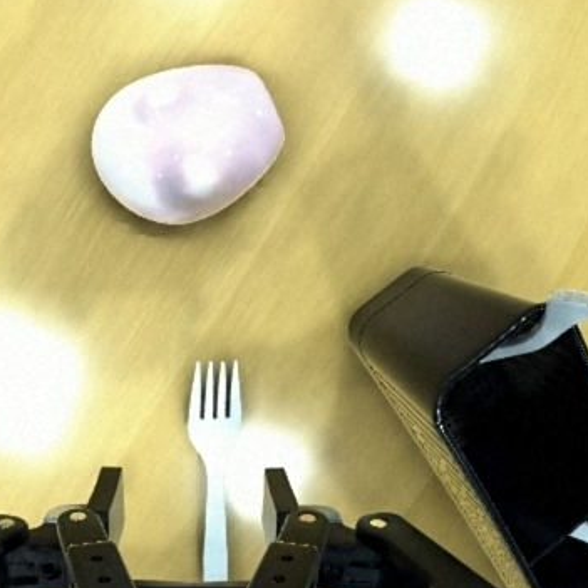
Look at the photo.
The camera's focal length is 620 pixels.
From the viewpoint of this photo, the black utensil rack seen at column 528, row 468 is 263 millimeters away.
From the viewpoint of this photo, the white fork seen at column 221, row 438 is 291 millimeters away.
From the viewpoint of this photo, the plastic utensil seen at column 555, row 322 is 191 millimeters away.
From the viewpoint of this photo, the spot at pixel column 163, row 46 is 258 millimeters away.
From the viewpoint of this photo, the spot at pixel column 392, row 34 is 281 millimeters away.
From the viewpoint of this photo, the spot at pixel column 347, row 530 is 163 millimeters away.
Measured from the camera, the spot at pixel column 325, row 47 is 275 millimeters away.
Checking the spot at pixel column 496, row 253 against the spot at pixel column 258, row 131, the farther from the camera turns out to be the spot at pixel column 496, row 253.
